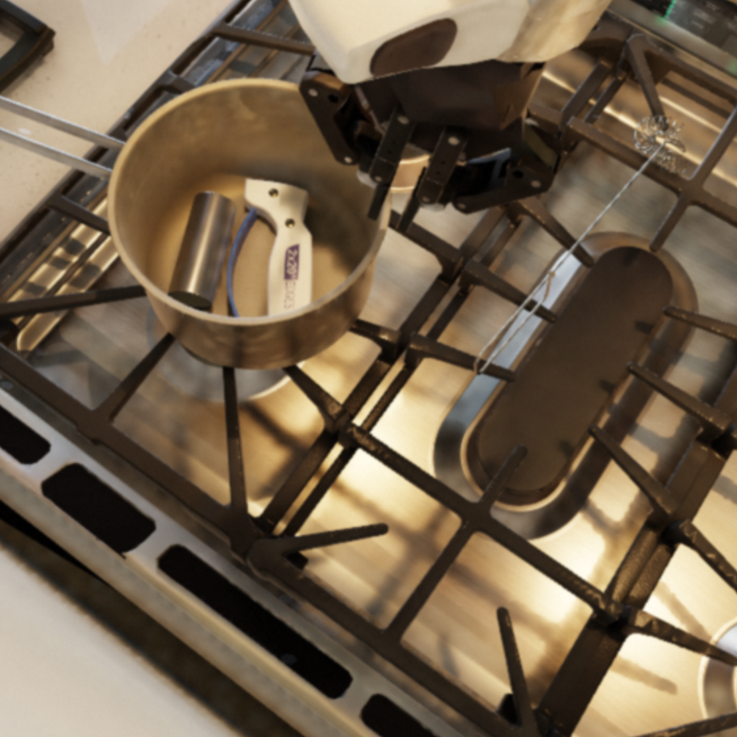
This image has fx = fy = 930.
### Taking 40 inches as the threshold, is the small coil whisk seen at [489, 345] beyond it from the camera?
(1) Yes
(2) No
2

### Give me the range from the camera to the metal cylinder seen at [205, 244].
(1) 24.8 inches
(2) 37.7 inches
(3) 16.4 inches
(4) 10.8 inches
1

### Using depth, how far is the metal cylinder seen at [205, 244] from the knife sharpener seen at [294, 235]?
(1) 2.5 inches
(2) 4.4 inches
(3) 7.5 inches
1

### depth from camera for the knife sharpener seen at [294, 235]
(1) 14.7 inches
(2) 25.8 inches
(3) 8.3 inches
2

### What is the depth value of point [318, 540]?
(1) 23.5 inches
(2) 6.6 inches
(3) 12.5 inches
1

